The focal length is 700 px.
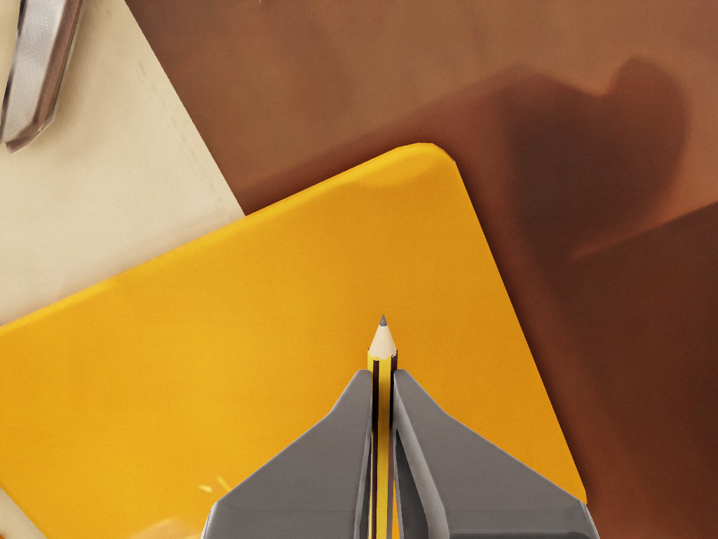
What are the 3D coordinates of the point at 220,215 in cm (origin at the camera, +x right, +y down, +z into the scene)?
(-4.5, -1.7, 22.7)

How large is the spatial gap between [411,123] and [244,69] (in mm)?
52

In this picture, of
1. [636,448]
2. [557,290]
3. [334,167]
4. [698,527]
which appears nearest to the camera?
[334,167]

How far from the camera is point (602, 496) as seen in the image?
28.7 cm

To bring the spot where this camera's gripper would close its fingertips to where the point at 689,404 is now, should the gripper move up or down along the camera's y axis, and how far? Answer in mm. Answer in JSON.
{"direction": "down", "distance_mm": 22}

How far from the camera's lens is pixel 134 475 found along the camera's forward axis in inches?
10.64

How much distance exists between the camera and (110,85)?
0.680ft

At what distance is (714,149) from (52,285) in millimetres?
219

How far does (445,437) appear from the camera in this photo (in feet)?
0.387

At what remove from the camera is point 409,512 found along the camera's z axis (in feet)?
0.477

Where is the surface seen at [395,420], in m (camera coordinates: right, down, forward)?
(0.008, 0.033, 0.154)

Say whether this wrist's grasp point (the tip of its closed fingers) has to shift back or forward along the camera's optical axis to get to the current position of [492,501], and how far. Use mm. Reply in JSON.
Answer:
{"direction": "back", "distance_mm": 75}

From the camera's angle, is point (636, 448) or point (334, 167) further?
point (636, 448)

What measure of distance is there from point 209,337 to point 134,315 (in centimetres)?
2.6

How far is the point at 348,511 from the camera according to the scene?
0.298 feet

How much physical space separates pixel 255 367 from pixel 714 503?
0.647 feet

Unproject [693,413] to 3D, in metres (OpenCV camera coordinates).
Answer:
(0.127, 0.055, 0.268)

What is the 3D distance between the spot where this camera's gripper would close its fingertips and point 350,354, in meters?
0.079

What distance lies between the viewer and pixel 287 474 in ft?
0.337

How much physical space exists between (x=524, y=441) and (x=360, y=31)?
16.0 cm

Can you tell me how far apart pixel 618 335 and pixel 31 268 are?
20.3 centimetres

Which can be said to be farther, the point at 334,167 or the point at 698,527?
the point at 698,527

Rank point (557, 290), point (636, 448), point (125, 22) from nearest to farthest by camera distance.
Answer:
point (125, 22) < point (557, 290) < point (636, 448)

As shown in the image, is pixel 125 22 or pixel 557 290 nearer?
pixel 125 22

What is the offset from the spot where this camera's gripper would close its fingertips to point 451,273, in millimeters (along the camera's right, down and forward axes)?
(25, -28, 64)

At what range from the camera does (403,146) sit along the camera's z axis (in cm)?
21.6

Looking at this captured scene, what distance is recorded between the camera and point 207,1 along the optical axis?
0.198 meters
